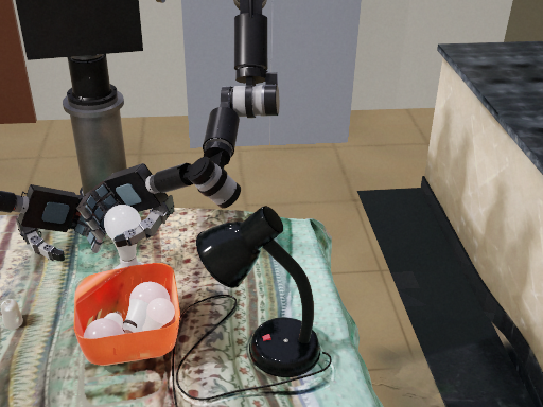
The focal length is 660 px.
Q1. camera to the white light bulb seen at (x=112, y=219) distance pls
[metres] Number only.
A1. 1.52

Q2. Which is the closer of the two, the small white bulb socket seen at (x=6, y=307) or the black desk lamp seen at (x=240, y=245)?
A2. black desk lamp

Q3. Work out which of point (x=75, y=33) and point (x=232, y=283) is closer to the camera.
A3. point (x=232, y=283)

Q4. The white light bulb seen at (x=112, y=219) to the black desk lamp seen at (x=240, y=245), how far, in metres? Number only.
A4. 0.39

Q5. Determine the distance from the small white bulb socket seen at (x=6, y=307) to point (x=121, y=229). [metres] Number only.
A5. 0.30

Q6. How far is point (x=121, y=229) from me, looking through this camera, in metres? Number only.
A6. 1.52

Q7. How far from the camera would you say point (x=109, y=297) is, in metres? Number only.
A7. 1.48

